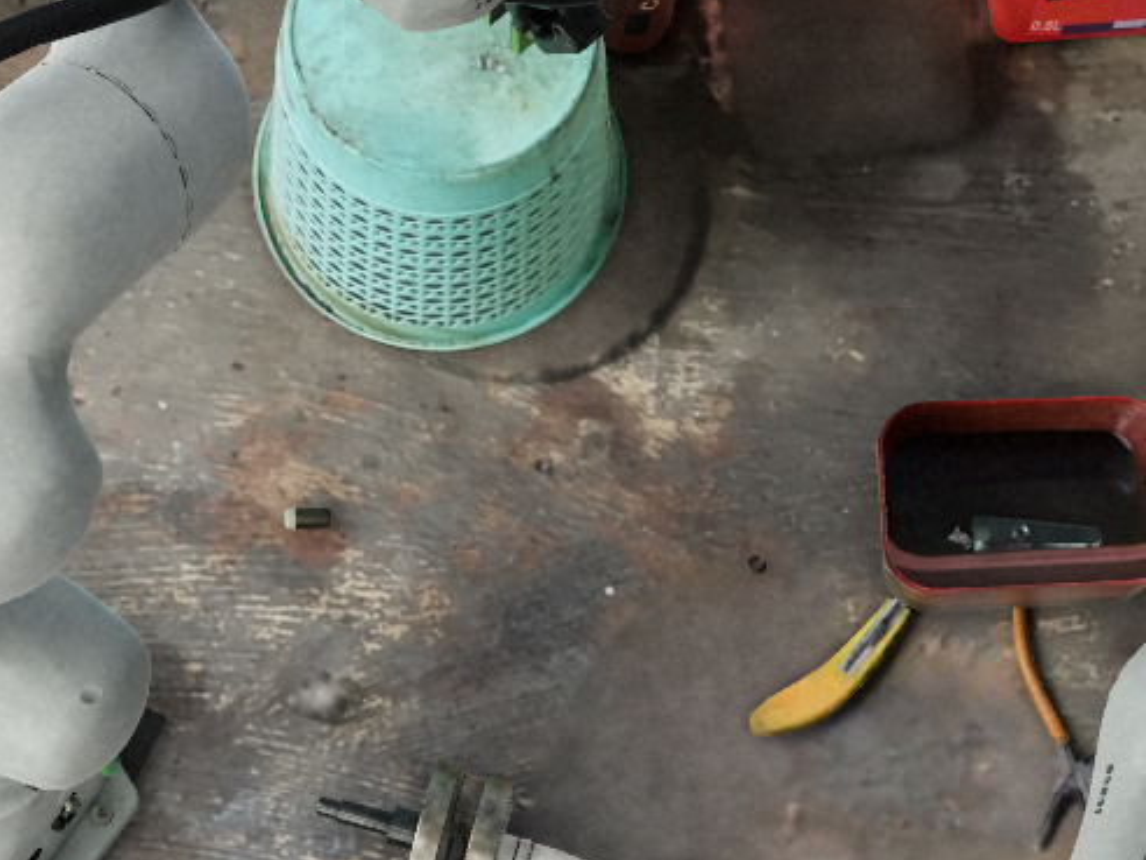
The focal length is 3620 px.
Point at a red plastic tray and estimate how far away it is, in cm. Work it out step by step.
Position in the image: (925, 572)
Edges: (1010, 398), (1016, 607)
Span in pixels = √((1016 − 1010)² + (607 − 398)²) = 209 px
True span ≈ 13.3 cm
Distance = focal length × true span ÷ span in pixels = 3620 × 13.3 ÷ 209 = 230.4 cm
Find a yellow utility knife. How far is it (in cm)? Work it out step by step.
Position in the image: (800, 695)
Edges: (764, 736), (912, 611)
Span in pixels = √((912 − 764)² + (736 − 611)²) = 194 px
True span ≈ 12.7 cm
Distance = focal length × true span ÷ span in pixels = 3620 × 12.7 ÷ 194 = 237.0 cm
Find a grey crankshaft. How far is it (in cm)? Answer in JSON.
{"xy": [483, 805], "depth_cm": 219.4}
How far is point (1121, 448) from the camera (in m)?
2.340
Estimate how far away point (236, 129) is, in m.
1.711
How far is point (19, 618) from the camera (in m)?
1.935
